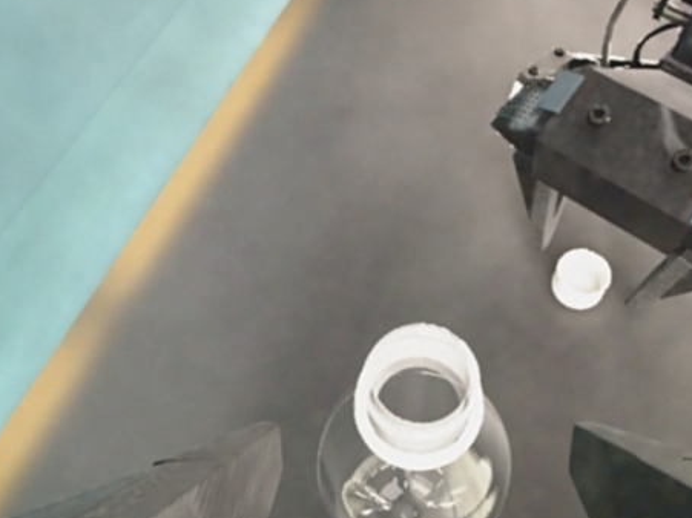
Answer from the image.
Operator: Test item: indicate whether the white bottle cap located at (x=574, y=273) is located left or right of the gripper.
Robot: right
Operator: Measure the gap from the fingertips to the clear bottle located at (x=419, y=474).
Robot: approximately 36 mm
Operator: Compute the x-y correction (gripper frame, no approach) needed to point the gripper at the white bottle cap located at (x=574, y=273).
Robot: right 98 mm / down 60 mm
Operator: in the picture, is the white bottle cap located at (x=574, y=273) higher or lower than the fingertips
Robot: higher
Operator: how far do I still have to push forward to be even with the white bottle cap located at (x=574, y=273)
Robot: approximately 250 mm
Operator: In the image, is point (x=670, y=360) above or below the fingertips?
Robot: above
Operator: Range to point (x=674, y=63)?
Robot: approximately 254 mm
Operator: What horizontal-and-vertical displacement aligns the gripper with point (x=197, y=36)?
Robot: left 140 mm / up 74 mm
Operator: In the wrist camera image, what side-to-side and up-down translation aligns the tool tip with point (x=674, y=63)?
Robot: right 103 mm / up 64 mm
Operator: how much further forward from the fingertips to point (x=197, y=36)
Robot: approximately 335 mm
